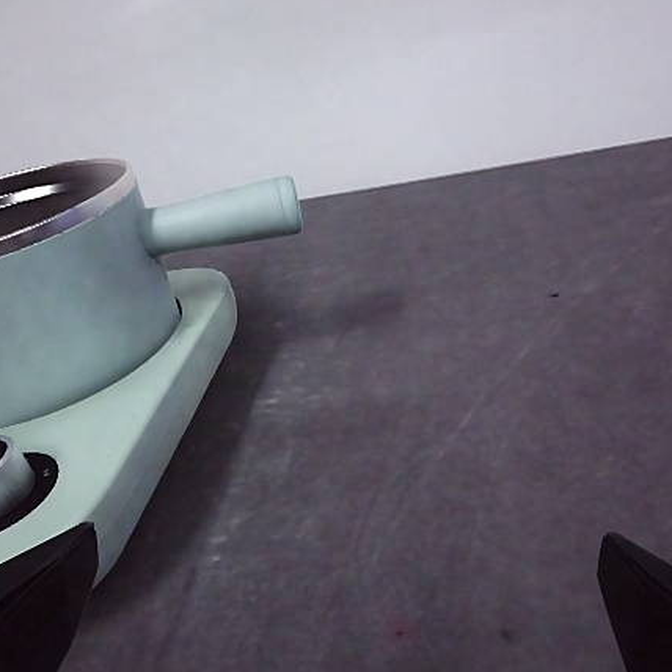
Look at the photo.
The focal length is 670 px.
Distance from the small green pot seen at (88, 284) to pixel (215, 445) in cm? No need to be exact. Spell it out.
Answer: Eleven centimetres.
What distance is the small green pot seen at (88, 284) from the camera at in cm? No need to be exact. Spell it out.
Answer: Thirty-one centimetres.
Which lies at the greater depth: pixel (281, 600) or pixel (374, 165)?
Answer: Pixel (374, 165).
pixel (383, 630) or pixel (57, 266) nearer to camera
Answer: Pixel (383, 630).
